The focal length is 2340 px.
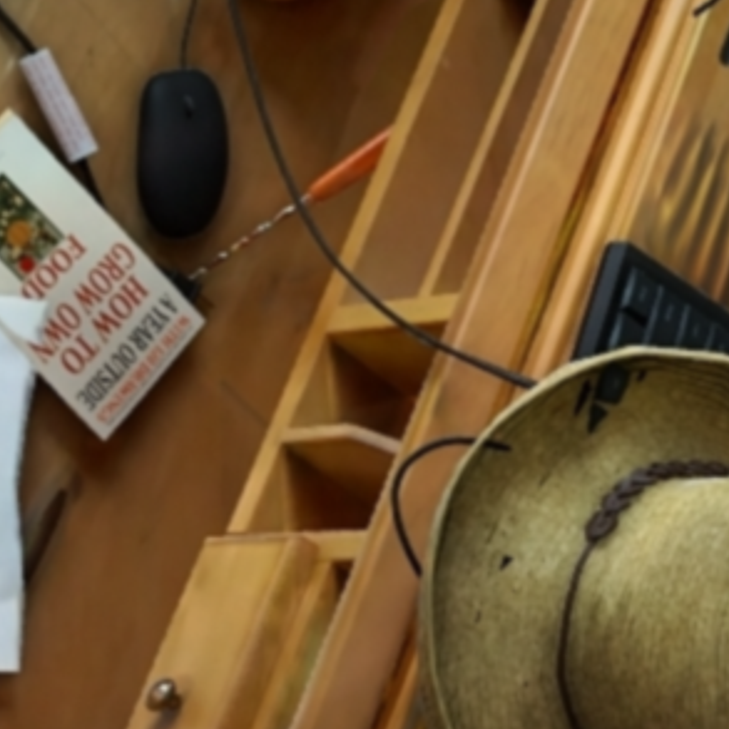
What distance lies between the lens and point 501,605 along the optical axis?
1.041 meters

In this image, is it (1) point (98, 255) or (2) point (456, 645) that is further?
(1) point (98, 255)

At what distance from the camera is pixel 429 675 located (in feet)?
3.322

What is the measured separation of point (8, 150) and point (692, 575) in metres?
0.569

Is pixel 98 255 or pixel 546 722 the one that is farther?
pixel 98 255

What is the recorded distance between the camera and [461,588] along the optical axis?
1.047 m

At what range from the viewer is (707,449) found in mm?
1119

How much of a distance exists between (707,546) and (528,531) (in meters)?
0.086

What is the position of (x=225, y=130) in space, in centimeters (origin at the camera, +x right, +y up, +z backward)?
(-8.6, 14.5, -148.2)

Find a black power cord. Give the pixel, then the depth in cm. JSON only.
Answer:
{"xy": [70, 128], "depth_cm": 141.5}

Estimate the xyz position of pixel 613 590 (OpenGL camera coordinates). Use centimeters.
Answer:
(10.9, -9.9, -101.8)

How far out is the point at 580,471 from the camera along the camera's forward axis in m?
1.076

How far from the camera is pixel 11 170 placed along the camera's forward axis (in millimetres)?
1398

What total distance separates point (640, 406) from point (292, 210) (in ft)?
1.445

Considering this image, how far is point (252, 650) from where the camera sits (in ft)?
3.975

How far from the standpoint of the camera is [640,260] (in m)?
1.122

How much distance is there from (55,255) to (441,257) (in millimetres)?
248

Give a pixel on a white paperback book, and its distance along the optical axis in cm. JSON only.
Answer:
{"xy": [3, 237], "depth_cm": 138.9}
